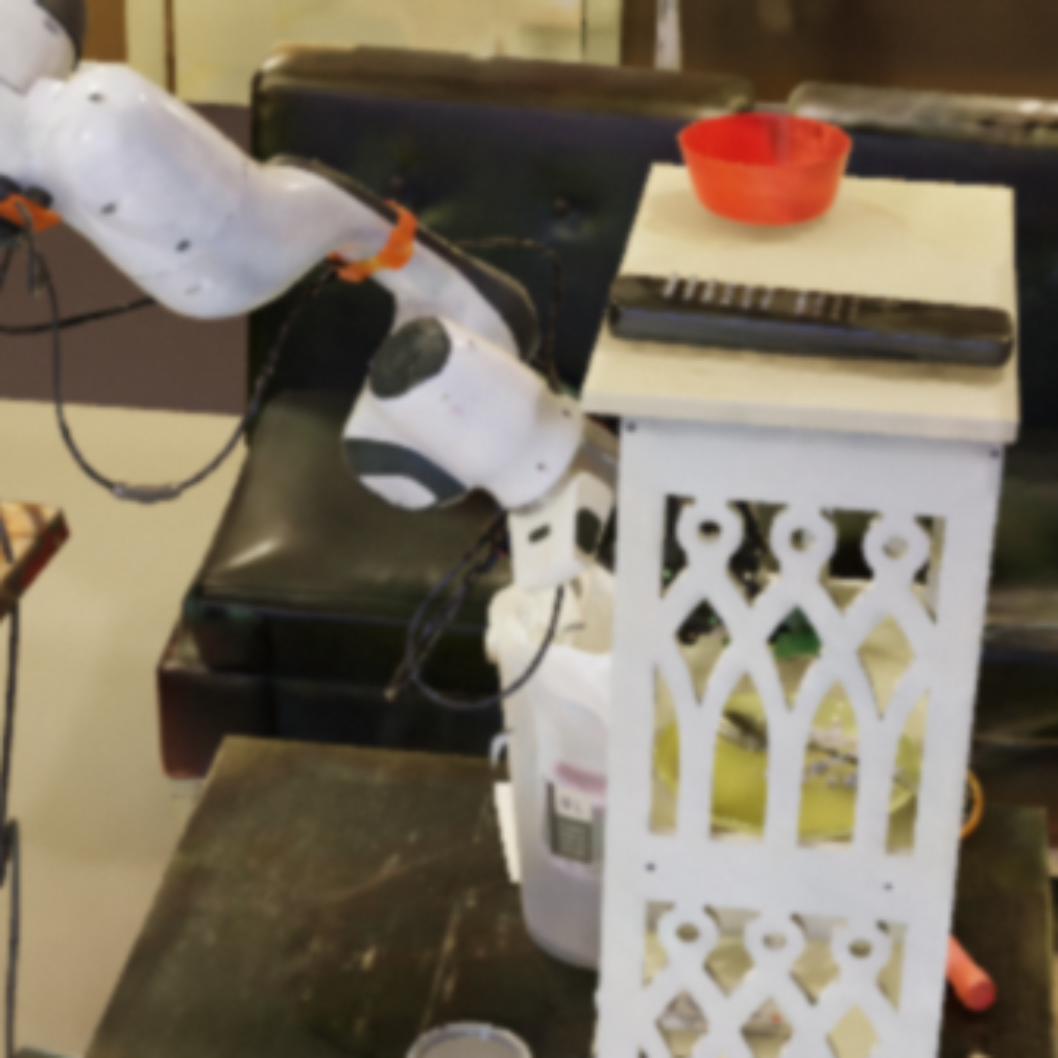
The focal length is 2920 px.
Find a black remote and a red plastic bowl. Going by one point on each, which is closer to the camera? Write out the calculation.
Black remote: pixel (784, 311), depth ~ 181.5 cm
Red plastic bowl: pixel (724, 148), depth ~ 207.7 cm
Comparison: 181.5 < 207.7
Answer: black remote
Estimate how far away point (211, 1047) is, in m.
2.390
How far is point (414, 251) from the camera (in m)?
2.009
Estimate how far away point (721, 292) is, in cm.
183.9
